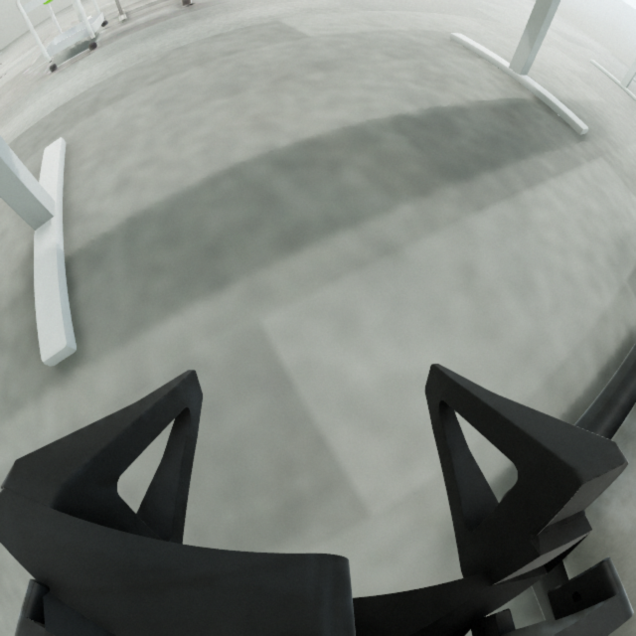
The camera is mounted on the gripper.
Comparing the surface at (240,422) with the surface at (471,472), the object at greater depth is the surface at (240,422).
The segment joining the surface at (240,422) and the surface at (25,276) has a length of 18.9 in.
Looking through the camera, the surface at (134,333) is about 14.1 in away.
Seen from the camera, the surface at (494,67) lies at a depth of 26.6 in.
In the real scene, the surface at (54,207) and the surface at (134,333) are separated by 12.9 in, point to point.
In this photo, of the surface at (25,276) and the surface at (59,317), the more distant one is the surface at (25,276).
The surface at (494,67) lies at a distance from the surface at (59,317) of about 50.3 in.
The surface at (54,207) lies at roughly 15.9 in from the camera.
